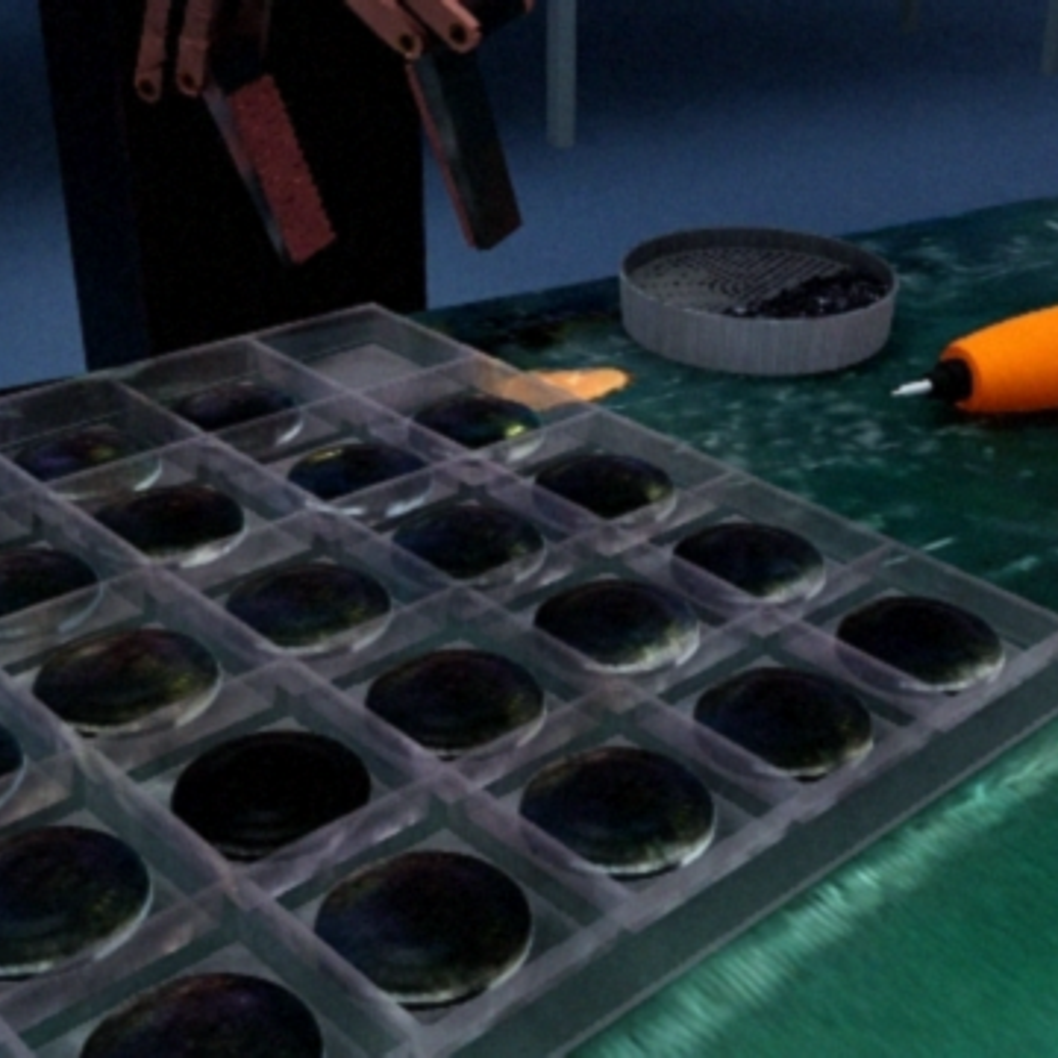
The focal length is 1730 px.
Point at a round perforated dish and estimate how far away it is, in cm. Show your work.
Position in the image: (762, 274)
Edges: (620, 301), (895, 301)
Apparent span = 895 − 620 = 275 px
Real span ≈ 10.6 cm
Distance = focal length × real span ÷ apparent span = 1730 × 10.6 ÷ 275 = 66.7 cm
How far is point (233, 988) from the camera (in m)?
0.336
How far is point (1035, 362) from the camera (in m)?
0.610
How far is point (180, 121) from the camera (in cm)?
74.5
